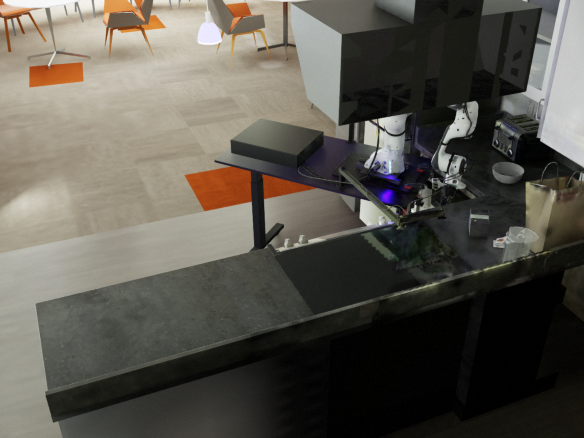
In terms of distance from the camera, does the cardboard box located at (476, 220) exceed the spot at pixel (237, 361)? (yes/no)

Yes.

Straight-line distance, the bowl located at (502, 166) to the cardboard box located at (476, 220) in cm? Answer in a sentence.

As the crow flies, the bowl located at (502, 166) to the cardboard box located at (476, 220) is 70 cm.

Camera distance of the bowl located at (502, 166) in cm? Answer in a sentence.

Looking through the camera, the bowl located at (502, 166) is about 375 cm away.

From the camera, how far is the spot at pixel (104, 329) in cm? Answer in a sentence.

In camera coordinates, the spot at pixel (104, 329) has a depth of 268 cm.

